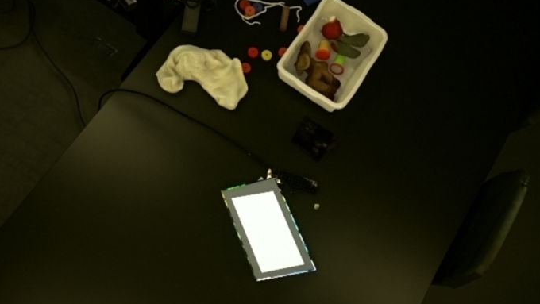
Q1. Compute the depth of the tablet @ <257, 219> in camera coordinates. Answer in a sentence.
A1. Measured from the camera, the tablet @ <257, 219> is 161 centimeters away.

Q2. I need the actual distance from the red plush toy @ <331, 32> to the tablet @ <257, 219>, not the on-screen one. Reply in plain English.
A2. Straight-line distance, the red plush toy @ <331, 32> to the tablet @ <257, 219>: 71 centimeters.

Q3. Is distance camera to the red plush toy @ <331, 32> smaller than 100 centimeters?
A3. nope

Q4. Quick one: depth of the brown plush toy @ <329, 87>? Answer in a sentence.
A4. From where the picture was taken, the brown plush toy @ <329, 87> is about 181 centimeters away.

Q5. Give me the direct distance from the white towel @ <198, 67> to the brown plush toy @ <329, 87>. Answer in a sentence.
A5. The actual distance between the white towel @ <198, 67> and the brown plush toy @ <329, 87> is close to 45 centimeters.

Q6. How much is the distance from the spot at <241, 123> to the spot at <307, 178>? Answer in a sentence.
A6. Between the spot at <241, 123> and the spot at <307, 178>, the distance is 28 centimeters.

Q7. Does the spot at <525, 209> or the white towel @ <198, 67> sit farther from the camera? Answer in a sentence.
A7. Given the spot at <525, 209> and the white towel @ <198, 67>, the farther one from the lens is the spot at <525, 209>.

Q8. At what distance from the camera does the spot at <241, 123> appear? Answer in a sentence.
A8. From the lens, the spot at <241, 123> is about 176 centimeters away.

